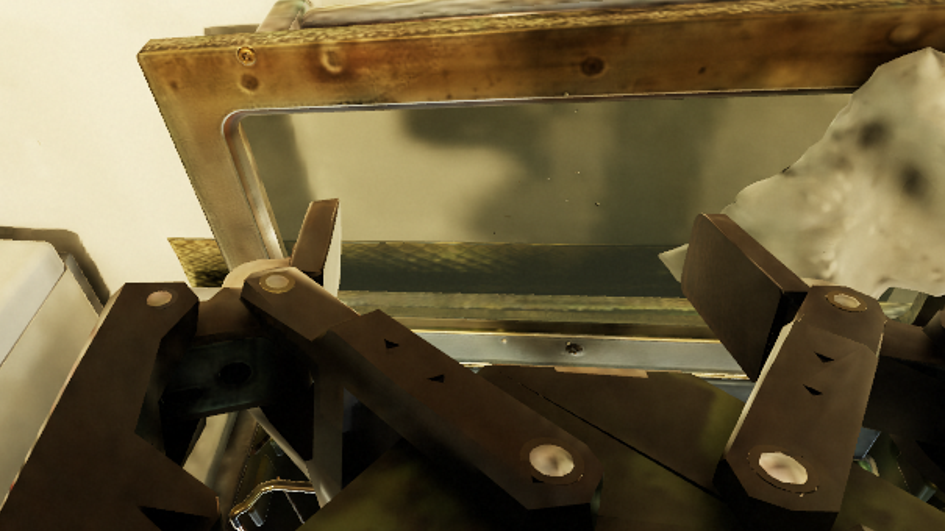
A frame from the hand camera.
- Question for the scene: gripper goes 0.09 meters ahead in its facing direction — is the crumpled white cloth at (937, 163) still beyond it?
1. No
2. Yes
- 1
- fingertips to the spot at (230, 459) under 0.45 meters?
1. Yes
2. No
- 1
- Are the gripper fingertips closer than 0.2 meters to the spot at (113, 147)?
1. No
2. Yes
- 1
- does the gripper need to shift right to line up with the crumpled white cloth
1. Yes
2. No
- 1
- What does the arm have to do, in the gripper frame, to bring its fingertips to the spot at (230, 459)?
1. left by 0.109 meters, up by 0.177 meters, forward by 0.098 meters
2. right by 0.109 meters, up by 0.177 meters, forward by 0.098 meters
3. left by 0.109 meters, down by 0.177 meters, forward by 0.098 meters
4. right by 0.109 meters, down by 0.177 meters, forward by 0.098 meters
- 3
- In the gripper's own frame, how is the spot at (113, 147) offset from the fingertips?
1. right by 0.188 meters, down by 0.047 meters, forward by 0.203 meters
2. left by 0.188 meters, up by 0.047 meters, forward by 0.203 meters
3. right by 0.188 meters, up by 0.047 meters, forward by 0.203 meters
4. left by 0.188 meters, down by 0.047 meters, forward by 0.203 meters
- 4
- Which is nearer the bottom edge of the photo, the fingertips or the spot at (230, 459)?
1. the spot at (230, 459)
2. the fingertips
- 1
